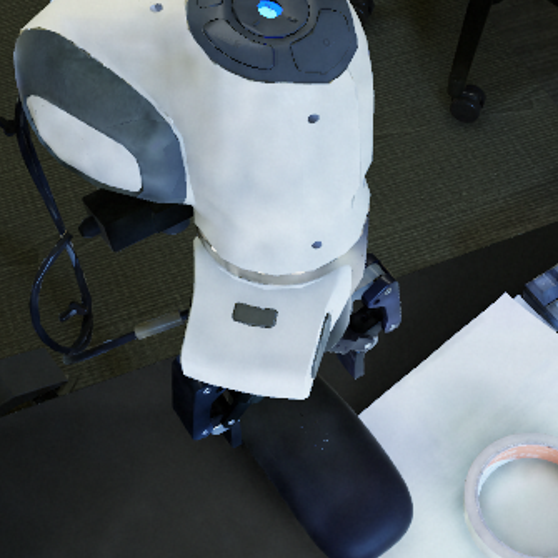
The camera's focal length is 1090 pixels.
[INFO] camera range to the black rounded case at (343, 492): 0.73 m.
[INFO] point (182, 147) distance from viewpoint: 0.48 m.
[INFO] point (60, 357) distance from viewpoint: 1.70 m.
[INFO] point (412, 448) camera distance: 0.79 m.
[INFO] point (39, 244) farther than point (125, 112) by: 1.36 m.
[INFO] farther from viewpoint point (105, 5) vs point (347, 467): Point (347, 467).
